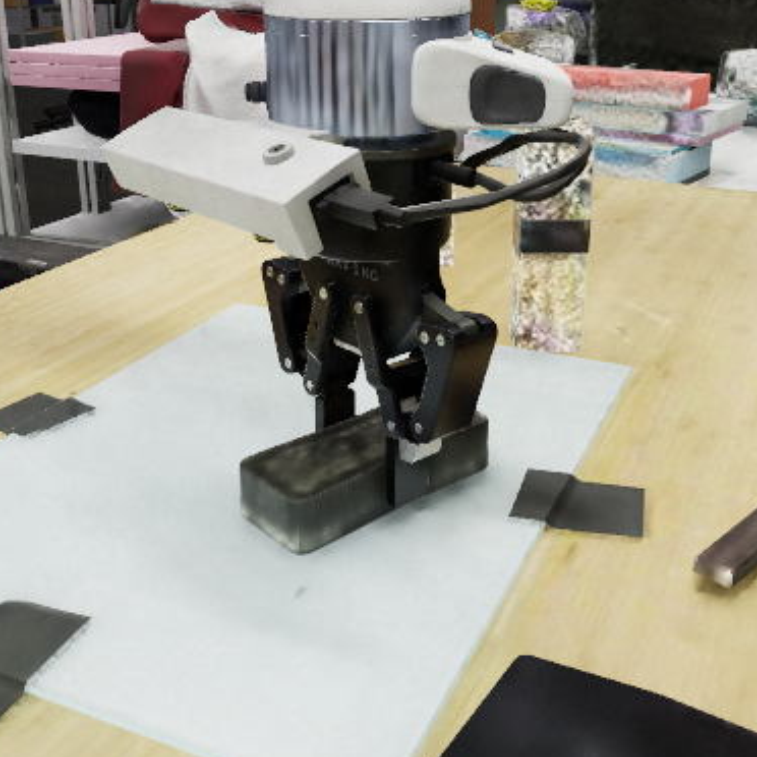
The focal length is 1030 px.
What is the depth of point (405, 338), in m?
0.461
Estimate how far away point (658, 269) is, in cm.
87.2
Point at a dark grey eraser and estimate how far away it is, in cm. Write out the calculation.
Pixel: (344, 462)
Endpoints: (244, 518), (386, 464)
Size in the image = sqrt((386 - 244)^2 + (518 - 464)^2) = 152 px
Actual size ≈ 7.2 cm
Depth = focal length * actual size / size in the image = 1030 * 7.2 / 152 = 48.8 cm
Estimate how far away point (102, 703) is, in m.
0.375
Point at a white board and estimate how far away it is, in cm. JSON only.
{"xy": [357, 703], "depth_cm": 37.5}
